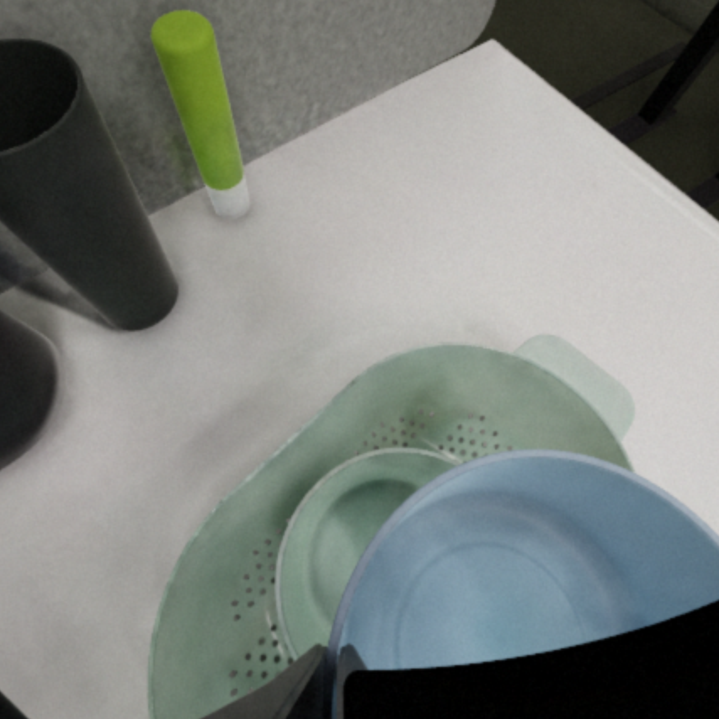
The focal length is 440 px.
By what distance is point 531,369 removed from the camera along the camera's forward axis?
0.846 ft

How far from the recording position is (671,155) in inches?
51.80

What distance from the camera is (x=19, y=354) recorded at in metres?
0.281

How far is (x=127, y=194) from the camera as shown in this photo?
26.0 centimetres

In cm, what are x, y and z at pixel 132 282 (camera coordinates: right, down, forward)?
(-15.4, -5.2, 29.8)

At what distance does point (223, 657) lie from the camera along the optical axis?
0.243 m

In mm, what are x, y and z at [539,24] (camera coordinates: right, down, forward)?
(620, -1147, 1525)

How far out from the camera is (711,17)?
1.087 m

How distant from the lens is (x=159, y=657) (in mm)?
190

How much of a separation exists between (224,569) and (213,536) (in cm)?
4.2

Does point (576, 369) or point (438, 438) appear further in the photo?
point (438, 438)

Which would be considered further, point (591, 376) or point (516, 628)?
point (591, 376)

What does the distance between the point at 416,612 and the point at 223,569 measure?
150 millimetres

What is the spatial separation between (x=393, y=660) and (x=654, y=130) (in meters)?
1.708

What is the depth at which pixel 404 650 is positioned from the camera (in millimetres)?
140

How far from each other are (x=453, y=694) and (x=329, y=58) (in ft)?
1.564

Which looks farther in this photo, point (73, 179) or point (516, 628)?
point (73, 179)
